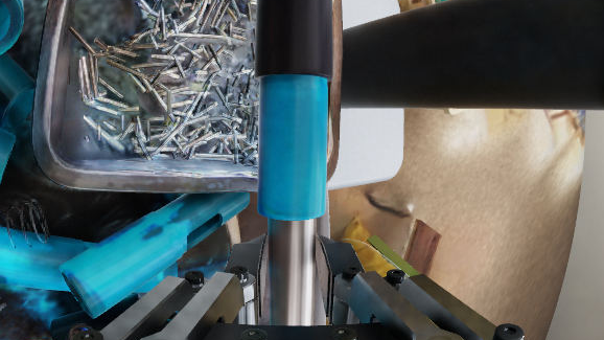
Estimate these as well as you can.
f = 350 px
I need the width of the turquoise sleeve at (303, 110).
About 0.028 m, judging by the image.
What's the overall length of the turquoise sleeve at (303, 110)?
0.058 m, roughly.
